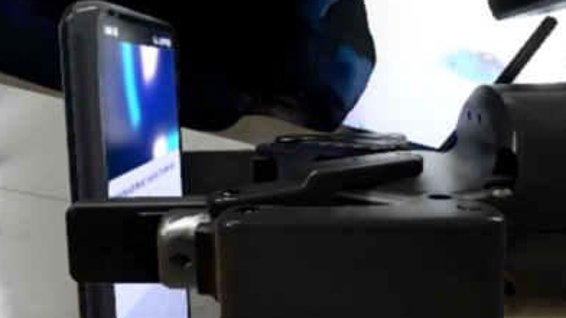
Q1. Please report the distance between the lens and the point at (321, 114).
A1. About 315 mm from the camera.

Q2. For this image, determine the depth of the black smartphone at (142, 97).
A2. Estimated at 171 mm.

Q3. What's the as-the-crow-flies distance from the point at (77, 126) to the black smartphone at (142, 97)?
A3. Looks like 35 mm.

